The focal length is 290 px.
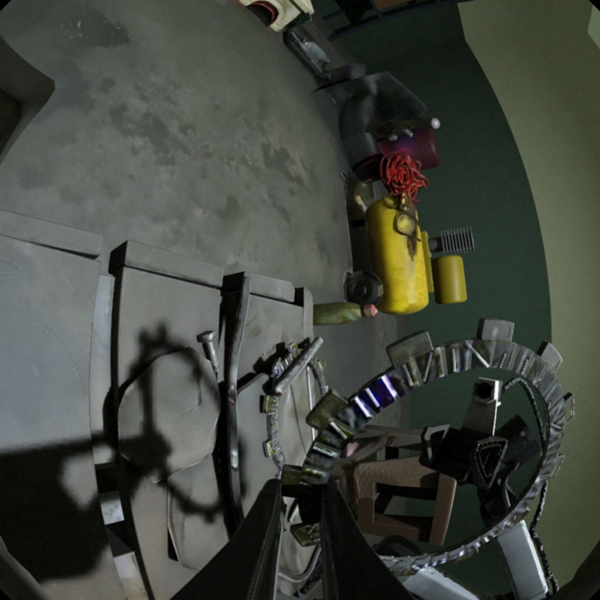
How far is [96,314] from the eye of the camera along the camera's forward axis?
0.392 feet

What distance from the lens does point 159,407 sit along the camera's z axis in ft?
0.412

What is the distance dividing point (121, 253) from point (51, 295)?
0.046m

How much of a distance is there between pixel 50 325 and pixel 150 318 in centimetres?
5.5

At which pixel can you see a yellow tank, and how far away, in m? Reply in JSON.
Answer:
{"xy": [443, 275], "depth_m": 1.040}

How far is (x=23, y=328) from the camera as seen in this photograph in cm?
8.2

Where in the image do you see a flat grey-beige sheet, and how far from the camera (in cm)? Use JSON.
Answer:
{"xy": [164, 420], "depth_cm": 12.6}

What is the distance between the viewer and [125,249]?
0.129 meters

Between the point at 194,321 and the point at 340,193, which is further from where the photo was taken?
the point at 340,193

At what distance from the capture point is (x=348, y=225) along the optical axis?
1245mm

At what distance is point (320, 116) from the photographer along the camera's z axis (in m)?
1.150

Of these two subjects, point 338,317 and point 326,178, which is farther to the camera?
point 326,178

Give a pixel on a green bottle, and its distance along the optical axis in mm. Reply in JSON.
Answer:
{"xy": [353, 313], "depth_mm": 694}

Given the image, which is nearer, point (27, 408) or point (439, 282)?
point (27, 408)

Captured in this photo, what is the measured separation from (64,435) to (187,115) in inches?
26.64

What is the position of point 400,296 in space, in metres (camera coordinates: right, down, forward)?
(0.378, -0.014, 1.037)

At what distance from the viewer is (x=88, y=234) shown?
0.370ft

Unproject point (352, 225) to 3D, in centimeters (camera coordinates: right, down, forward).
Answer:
(24.0, -34.2, 126.8)

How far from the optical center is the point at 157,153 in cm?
47.3

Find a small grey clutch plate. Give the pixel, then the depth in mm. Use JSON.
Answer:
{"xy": [384, 389], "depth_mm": 76}

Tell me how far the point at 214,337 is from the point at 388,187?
1.266 meters
